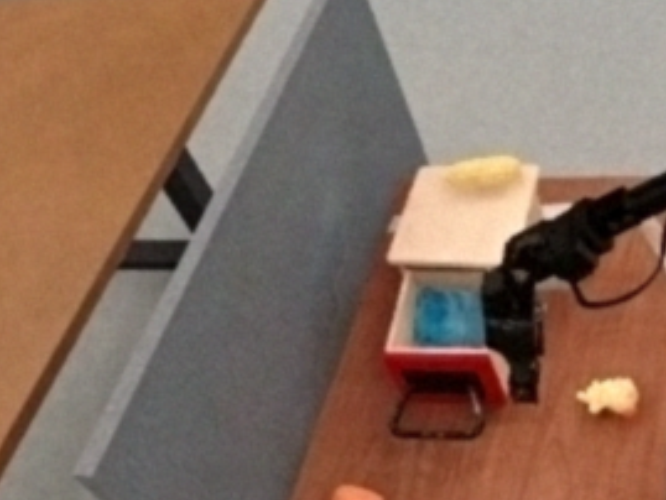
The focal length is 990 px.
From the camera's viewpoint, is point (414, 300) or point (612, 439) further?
point (414, 300)

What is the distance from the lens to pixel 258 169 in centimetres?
101.3

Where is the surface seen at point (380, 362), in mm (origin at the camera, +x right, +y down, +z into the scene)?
(57, 131, 1157)

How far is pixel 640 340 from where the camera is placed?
1053 mm

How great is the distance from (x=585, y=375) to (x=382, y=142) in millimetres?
424

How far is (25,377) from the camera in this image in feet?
4.352

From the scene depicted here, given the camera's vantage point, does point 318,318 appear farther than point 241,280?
Yes

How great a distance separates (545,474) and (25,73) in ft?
4.172

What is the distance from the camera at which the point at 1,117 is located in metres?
1.773

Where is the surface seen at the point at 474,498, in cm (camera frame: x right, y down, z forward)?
(14.5, 25.2, 100.3)

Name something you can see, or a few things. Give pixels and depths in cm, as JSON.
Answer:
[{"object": "yellow corn", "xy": [471, 176], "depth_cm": 112.3}, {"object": "drawer", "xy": [474, 375], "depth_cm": 102.5}]

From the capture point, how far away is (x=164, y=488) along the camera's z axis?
88.3 centimetres

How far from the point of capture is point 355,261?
1.225m

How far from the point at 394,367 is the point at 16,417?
515mm

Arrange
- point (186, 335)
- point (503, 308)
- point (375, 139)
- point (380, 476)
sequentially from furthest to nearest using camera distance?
1. point (375, 139)
2. point (380, 476)
3. point (186, 335)
4. point (503, 308)

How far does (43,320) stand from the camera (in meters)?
1.388

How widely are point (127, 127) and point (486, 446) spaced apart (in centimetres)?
86.8

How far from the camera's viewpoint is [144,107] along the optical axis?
1651 mm
